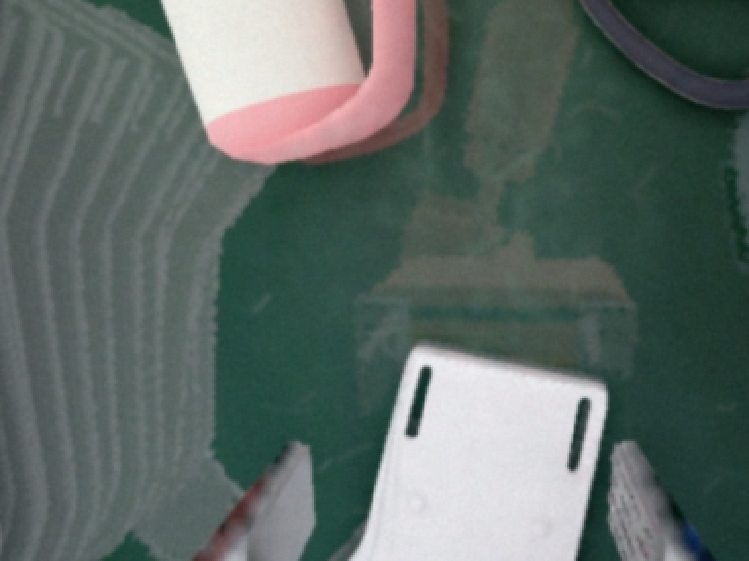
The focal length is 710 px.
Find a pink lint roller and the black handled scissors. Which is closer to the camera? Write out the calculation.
Pink lint roller: pixel (269, 55), depth ≈ 17.1 cm
Black handled scissors: pixel (610, 26), depth ≈ 20.2 cm
Compare the depths: 17.1 < 20.2
Closer to the camera: pink lint roller
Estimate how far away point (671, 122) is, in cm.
21.4
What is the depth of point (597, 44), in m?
0.209
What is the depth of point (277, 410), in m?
0.244
